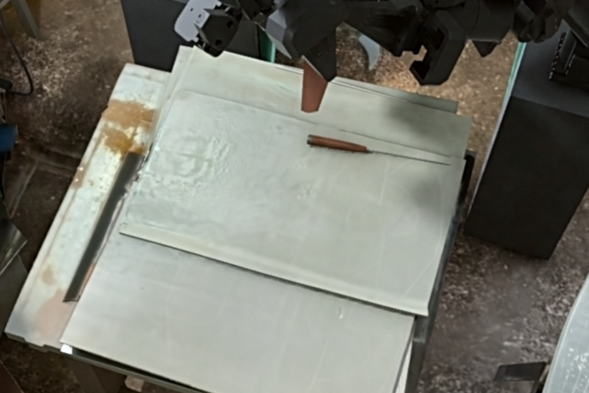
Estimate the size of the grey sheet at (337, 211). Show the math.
Real size ≈ 35.1 cm
Edges: (147, 164), (446, 238)
Size in the image = √((446 - 147)² + (238 - 164)²) = 308 px
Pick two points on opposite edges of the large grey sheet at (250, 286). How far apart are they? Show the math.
Real size ≈ 34.8 cm
Edges: (108, 238), (407, 339)
Size in the image = √((407 - 108)² + (339 - 238)²) = 316 px
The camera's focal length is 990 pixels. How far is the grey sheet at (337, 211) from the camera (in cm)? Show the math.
Distance from the camera = focal length × real size / size in the image = 990 × 35.1 / 308 = 112.8 cm
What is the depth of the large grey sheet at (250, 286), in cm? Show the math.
Distance from the camera = focal length × real size / size in the image = 990 × 34.8 / 316 = 109.0 cm
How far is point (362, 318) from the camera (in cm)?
106.0
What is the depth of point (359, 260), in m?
1.087
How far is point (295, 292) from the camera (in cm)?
107.6
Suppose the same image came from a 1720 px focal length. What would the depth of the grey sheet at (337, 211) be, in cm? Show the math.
Distance from the camera = focal length × real size / size in the image = 1720 × 35.1 / 308 = 196.0 cm
